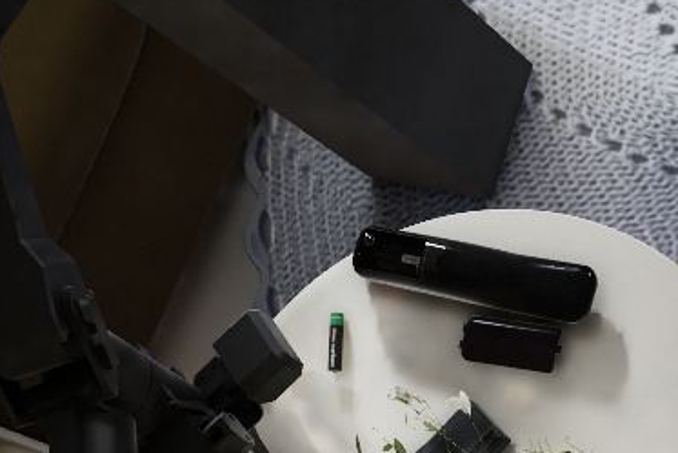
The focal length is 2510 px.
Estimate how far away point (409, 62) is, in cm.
224.1
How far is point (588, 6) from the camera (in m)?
2.440
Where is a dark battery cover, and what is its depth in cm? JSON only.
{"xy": [513, 344], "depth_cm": 175.1}
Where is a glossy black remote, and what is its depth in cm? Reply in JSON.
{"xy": [446, 273], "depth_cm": 176.1}
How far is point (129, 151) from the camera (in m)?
2.425
